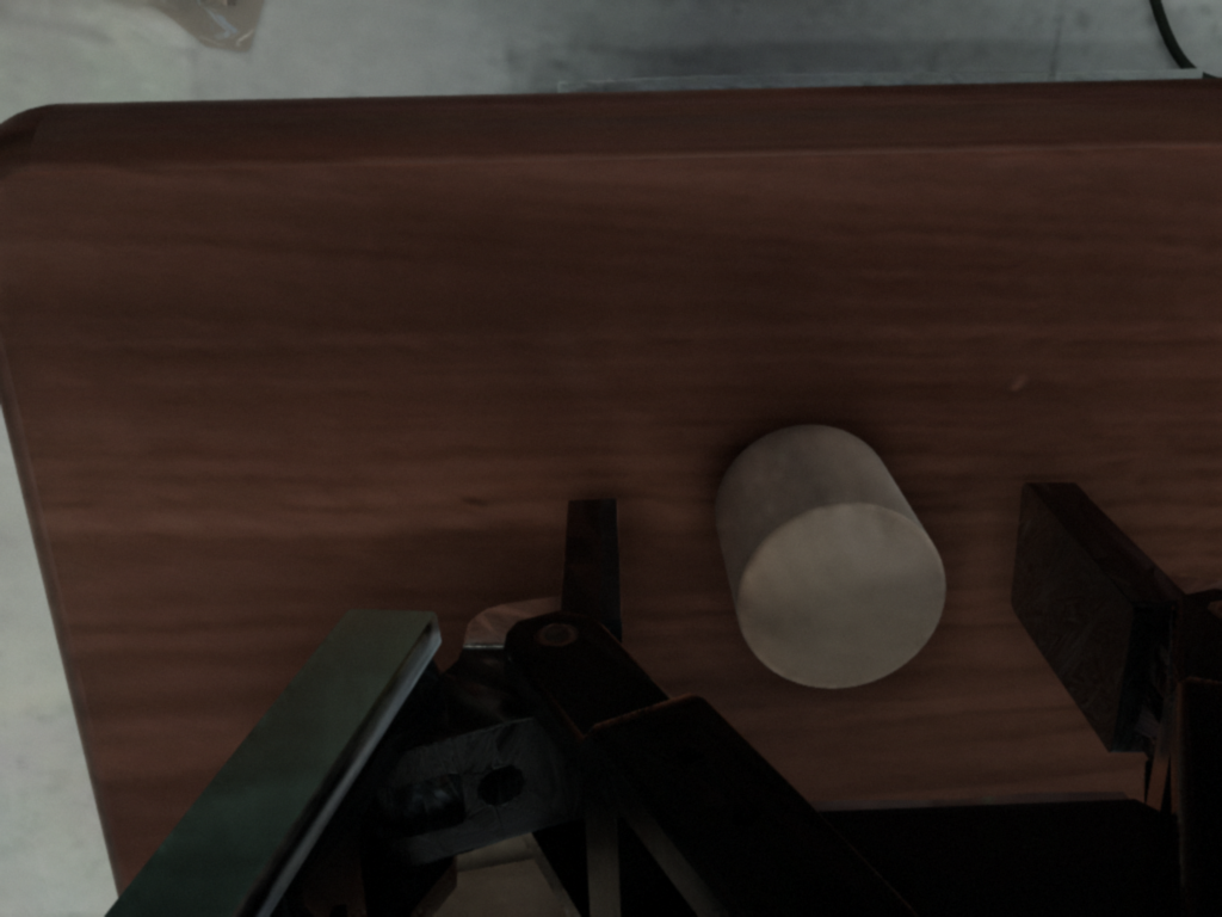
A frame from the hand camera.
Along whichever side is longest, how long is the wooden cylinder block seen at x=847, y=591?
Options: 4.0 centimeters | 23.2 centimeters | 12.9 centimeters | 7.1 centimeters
4.0 centimeters
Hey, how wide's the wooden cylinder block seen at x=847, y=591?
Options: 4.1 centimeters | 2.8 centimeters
2.8 centimeters
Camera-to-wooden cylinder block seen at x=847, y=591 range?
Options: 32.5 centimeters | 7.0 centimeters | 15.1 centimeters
15.1 centimeters
